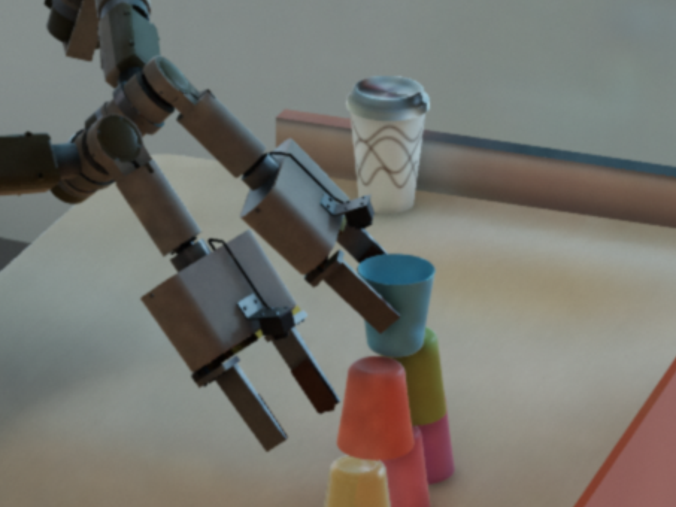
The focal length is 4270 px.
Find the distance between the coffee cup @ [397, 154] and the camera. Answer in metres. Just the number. 4.84
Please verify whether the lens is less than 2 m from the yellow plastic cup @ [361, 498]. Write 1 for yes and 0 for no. 0
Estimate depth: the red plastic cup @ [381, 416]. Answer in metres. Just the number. 4.08
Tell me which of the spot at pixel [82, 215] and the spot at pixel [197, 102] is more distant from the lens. spot at pixel [82, 215]
